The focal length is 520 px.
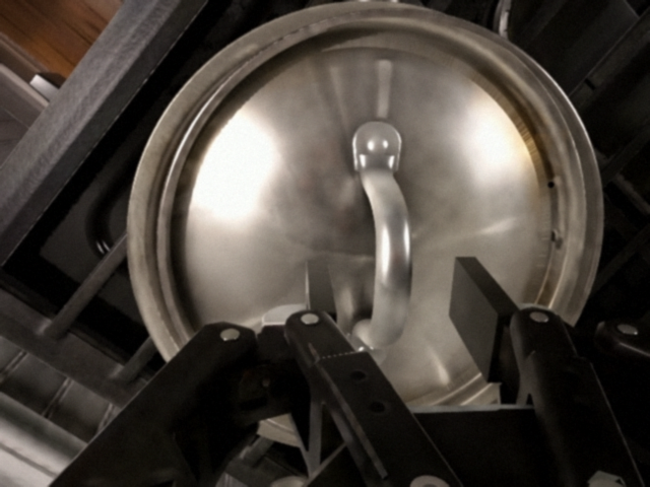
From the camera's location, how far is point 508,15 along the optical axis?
13.31 inches

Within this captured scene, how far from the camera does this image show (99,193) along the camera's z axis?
1.095ft

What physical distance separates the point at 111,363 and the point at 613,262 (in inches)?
13.26

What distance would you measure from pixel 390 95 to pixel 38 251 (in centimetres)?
25.8

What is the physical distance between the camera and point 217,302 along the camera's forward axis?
222 millimetres

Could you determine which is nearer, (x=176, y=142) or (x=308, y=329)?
(x=308, y=329)

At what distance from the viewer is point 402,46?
8.23 inches

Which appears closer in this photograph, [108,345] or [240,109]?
[240,109]

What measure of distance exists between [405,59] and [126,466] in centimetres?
18.0

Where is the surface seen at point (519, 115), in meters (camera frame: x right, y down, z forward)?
(0.083, -0.055, 0.223)

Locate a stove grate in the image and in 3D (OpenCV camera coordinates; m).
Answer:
(92, 103), at (-0.127, -0.077, 0.286)

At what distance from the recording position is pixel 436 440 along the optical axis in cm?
9.1

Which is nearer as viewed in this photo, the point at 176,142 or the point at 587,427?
the point at 587,427

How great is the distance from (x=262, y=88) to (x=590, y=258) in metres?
0.163

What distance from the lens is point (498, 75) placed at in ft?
0.701

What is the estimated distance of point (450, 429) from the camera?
0.309 feet

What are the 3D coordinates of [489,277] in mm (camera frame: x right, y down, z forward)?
(48, 10, 153)

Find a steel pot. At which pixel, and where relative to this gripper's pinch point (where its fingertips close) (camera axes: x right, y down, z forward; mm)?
(548, 81), offset (69, -79, 36)

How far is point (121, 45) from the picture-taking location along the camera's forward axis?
0.282 m
